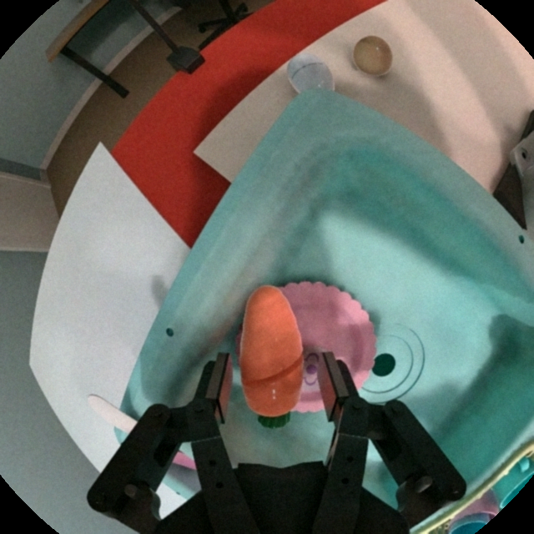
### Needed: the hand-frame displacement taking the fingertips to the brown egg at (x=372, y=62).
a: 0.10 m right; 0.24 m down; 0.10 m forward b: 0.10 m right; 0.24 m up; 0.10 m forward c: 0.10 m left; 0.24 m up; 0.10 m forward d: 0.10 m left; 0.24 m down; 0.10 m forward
b

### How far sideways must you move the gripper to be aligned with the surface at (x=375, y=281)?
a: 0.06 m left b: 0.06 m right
b

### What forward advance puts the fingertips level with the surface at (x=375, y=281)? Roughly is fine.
0.02 m

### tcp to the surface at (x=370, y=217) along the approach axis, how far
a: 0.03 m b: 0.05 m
a

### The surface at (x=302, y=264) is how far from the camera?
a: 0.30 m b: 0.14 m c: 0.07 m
b

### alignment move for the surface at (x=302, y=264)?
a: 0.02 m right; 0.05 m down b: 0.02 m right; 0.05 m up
b

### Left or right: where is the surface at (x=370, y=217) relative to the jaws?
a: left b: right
b

